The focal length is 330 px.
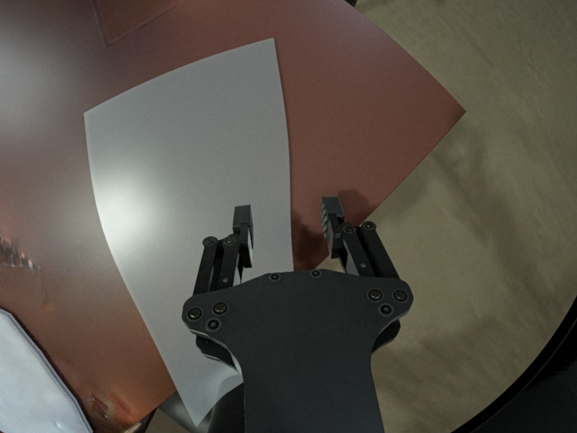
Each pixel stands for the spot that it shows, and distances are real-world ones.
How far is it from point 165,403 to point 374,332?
856 mm

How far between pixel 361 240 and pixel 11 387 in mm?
336

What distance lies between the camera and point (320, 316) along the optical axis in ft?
0.38

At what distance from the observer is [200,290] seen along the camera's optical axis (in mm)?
130

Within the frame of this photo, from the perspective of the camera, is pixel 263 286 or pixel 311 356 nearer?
pixel 311 356

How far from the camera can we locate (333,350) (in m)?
0.10

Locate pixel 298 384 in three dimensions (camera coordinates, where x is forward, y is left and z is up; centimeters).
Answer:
(9.5, -0.3, -5.4)

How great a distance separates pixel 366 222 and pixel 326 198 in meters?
0.03

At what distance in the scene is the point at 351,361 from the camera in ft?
0.33

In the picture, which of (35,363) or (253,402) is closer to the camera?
(253,402)

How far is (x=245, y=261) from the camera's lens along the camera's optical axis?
158 millimetres

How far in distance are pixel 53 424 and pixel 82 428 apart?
0.127ft

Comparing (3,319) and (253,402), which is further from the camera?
(3,319)

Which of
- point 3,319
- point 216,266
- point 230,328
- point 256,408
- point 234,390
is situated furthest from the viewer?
point 234,390

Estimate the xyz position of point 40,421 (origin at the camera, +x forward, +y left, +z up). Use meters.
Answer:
(0.202, 0.234, -0.196)

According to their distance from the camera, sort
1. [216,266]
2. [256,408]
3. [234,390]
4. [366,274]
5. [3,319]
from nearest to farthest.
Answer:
[256,408]
[366,274]
[216,266]
[3,319]
[234,390]

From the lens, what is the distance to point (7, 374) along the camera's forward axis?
7.72 inches

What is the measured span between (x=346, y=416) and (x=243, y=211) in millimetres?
111

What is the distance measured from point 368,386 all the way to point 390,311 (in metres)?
0.03

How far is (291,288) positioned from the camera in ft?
0.41

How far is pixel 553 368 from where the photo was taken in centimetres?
1.1

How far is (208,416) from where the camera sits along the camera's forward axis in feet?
2.43

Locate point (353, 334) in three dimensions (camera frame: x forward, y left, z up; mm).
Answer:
(108, -23, -42)
